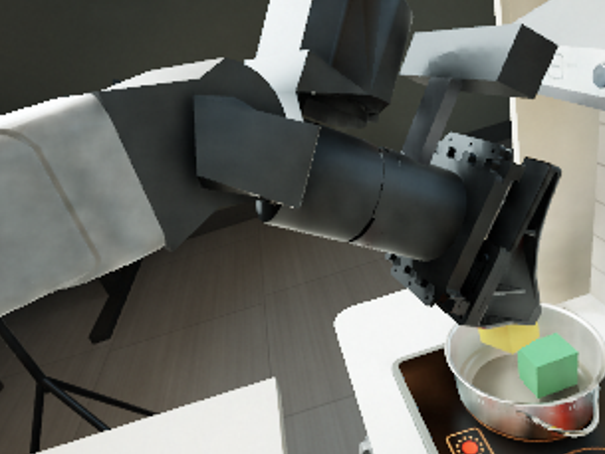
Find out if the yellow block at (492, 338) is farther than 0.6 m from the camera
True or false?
false
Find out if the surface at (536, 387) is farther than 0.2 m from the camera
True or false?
true
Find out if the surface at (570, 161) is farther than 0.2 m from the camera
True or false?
true
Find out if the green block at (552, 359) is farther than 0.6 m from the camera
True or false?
false
